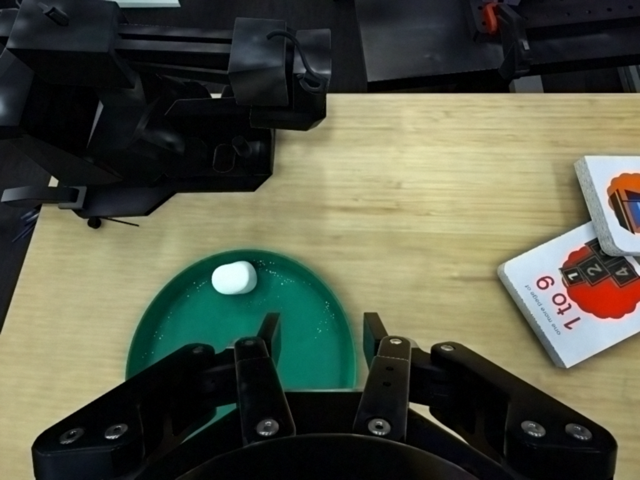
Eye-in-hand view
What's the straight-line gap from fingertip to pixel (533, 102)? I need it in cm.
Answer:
Straight-line range from the fingertips to pixel (533, 102): 32.3 centimetres.
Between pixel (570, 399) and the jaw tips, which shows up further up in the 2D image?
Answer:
In the 2D image, the jaw tips appear further up.
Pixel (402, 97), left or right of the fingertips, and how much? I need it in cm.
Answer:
The side-to-side move that centers the gripper on pixel (402, 97) is 8.5 centimetres right.
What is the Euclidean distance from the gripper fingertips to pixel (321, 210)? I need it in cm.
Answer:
Pixel (321, 210) lies roughly 15.6 centimetres from the fingertips.
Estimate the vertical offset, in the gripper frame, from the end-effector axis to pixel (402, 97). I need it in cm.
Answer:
To bring the jaws onto pixel (402, 97) vertically in the wrist view, the gripper should travel 17.5 centimetres up.
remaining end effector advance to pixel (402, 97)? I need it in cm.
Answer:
The forward distance from the fingertips along the approach axis to pixel (402, 97) is 19.0 centimetres.
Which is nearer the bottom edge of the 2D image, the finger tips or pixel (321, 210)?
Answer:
The finger tips are nearer the bottom of the 2D image than pixel (321, 210).
